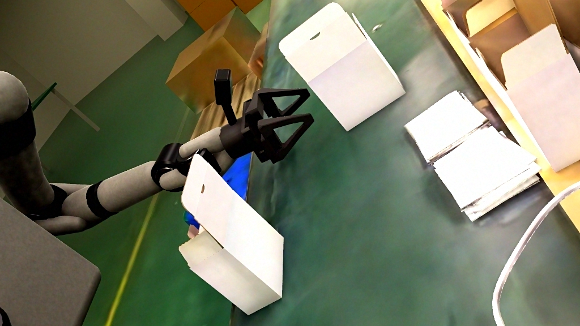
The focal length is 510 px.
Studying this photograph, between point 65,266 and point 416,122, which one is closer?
point 416,122

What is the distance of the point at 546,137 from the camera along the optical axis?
438 millimetres

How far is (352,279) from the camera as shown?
55.2 cm

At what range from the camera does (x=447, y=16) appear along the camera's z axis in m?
0.568

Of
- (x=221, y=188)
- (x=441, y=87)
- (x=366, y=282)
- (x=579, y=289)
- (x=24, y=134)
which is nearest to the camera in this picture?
(x=579, y=289)

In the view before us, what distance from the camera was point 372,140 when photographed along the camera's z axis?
716 millimetres

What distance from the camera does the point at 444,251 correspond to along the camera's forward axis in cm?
49.6

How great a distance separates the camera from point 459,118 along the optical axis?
0.605 meters

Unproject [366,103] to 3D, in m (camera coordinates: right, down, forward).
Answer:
(0.113, -0.088, 0.754)

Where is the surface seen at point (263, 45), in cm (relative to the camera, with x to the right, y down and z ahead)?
(-12.0, -52.6, 229.2)

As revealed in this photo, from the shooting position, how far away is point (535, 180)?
47.4cm

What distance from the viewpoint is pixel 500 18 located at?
1.595 ft

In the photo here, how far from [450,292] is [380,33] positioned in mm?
608

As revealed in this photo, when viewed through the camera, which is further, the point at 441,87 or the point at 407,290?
the point at 441,87

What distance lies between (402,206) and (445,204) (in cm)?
5.5

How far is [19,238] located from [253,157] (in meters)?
0.405

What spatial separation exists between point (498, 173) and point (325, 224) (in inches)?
9.17
